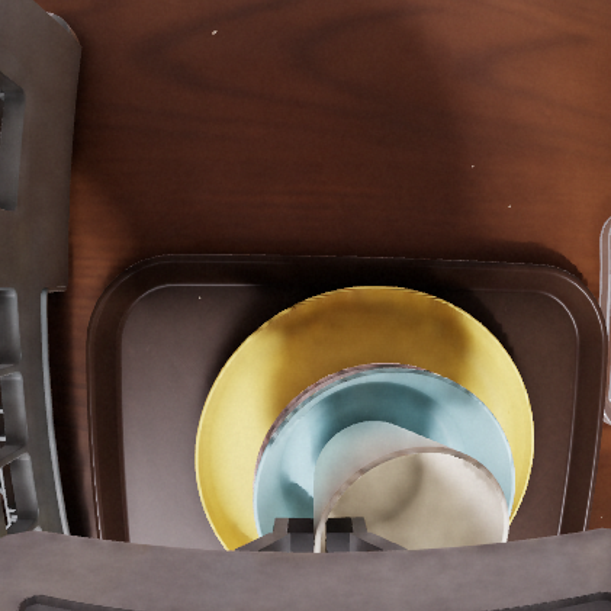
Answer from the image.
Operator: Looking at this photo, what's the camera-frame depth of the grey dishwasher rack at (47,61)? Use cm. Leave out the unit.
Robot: 23.4
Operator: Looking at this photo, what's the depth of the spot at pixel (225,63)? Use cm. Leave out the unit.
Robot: 28.4
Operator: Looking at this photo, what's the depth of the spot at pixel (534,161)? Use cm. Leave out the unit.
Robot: 29.5
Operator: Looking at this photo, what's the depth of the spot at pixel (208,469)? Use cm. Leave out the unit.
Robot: 26.8
